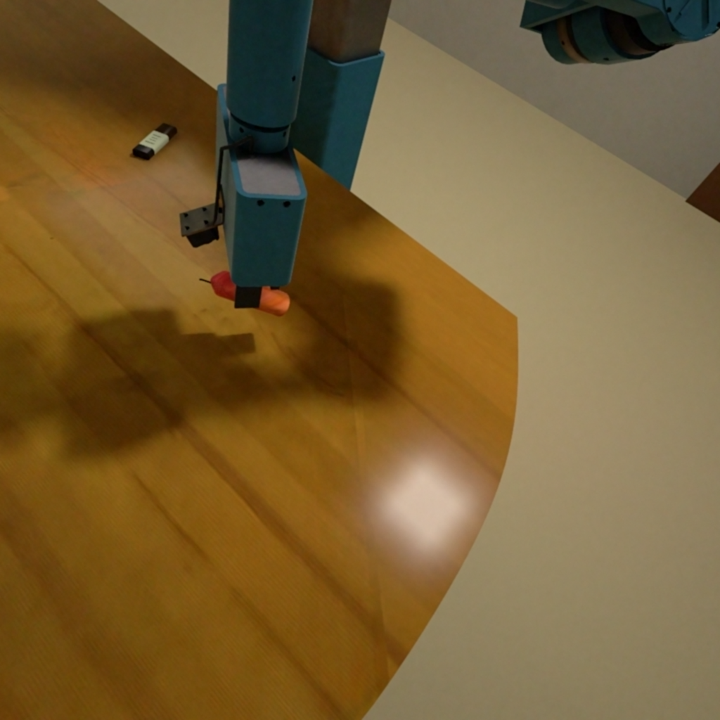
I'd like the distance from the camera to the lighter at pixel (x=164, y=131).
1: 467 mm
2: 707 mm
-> 2
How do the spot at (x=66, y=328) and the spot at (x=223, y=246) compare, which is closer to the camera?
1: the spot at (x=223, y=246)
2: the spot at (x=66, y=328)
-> 2
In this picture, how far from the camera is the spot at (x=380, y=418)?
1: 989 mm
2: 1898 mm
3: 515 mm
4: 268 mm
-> 3
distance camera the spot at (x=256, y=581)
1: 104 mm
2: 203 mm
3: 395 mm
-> 3
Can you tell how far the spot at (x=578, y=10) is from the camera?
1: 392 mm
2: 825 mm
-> 1
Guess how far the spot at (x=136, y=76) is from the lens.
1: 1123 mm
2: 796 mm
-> 2
